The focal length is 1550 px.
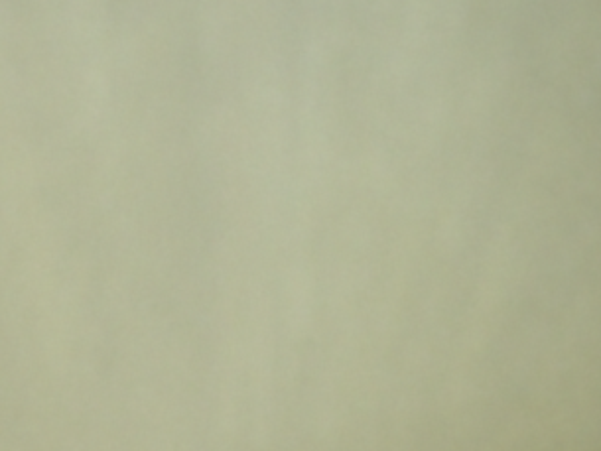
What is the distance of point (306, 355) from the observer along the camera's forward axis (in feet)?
0.43

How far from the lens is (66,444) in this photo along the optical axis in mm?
134

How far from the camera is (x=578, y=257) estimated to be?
11.0cm

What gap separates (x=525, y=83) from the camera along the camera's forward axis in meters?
0.10

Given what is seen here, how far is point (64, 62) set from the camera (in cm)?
10.0

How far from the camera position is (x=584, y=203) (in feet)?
0.35

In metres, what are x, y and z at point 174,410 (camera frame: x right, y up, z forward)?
(-0.011, -0.016, 0.136)

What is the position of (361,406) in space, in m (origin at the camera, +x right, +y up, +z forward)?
(0.005, -0.016, 0.135)

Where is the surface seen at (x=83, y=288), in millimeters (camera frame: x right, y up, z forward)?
(-17, -5, 119)

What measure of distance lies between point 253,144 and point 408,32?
1.5 centimetres

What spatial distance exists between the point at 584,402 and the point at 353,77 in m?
0.03

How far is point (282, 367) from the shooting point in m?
0.13

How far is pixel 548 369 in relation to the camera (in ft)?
0.39

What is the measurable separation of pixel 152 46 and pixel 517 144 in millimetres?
25

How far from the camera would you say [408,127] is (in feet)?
0.35
